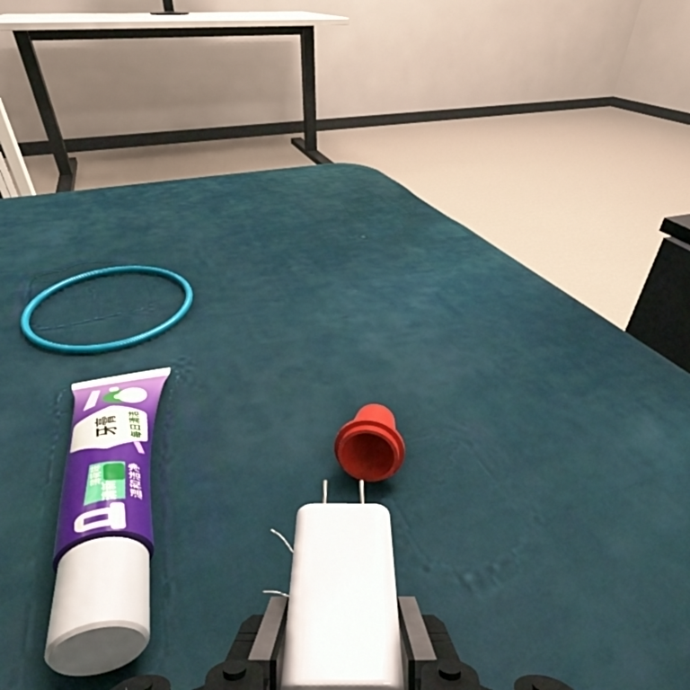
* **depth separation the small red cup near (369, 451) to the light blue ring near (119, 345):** 7.1 cm
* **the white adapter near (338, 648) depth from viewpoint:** 12.0 cm
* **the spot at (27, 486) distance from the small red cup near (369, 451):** 16.6 cm
